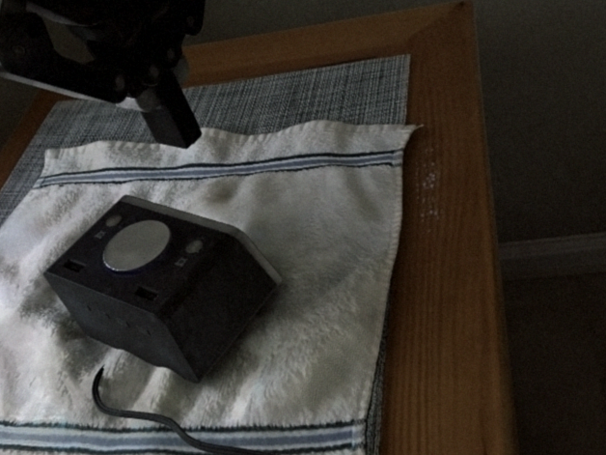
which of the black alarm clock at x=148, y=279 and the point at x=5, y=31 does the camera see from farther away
The black alarm clock at x=148, y=279, it's more distant.
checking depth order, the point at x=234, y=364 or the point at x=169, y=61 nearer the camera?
That would be the point at x=169, y=61.
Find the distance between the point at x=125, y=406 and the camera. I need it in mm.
The depth is 454 mm.
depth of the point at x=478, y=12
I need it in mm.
1000 mm from the camera.
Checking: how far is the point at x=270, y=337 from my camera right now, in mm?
I'd estimate 455 mm.
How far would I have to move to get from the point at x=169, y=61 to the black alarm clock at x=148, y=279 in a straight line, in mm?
Approximately 131 mm.
